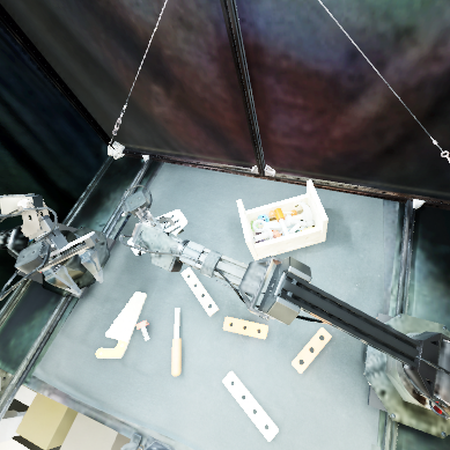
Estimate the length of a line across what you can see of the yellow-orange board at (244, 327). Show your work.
Real size ≈ 10.9 cm
Edge pixels: (224, 323), (267, 332)
Size in the image = sqrt((267 - 224)^2 + (332 - 323)^2) = 44 px
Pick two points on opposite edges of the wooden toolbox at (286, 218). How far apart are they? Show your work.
Real size ≈ 20.3 cm
Edge pixels: (243, 231), (323, 209)
Size in the image = sqrt((323 - 243)^2 + (231 - 209)^2) = 83 px
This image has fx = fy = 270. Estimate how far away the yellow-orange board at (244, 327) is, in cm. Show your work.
Depth = focal length * real size / size in the image = 270 * 10.9 / 44 = 66.9 cm
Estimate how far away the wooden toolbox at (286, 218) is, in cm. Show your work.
Depth = focal length * real size / size in the image = 270 * 20.3 / 83 = 66.0 cm
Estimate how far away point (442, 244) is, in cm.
70.6
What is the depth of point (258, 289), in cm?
47.2
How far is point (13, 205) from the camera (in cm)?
56.9
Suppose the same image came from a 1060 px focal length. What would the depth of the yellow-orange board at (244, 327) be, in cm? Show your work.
Depth = focal length * real size / size in the image = 1060 * 10.9 / 44 = 262.6 cm
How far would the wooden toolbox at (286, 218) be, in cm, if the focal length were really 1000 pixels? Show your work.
Depth = focal length * real size / size in the image = 1000 * 20.3 / 83 = 244.6 cm
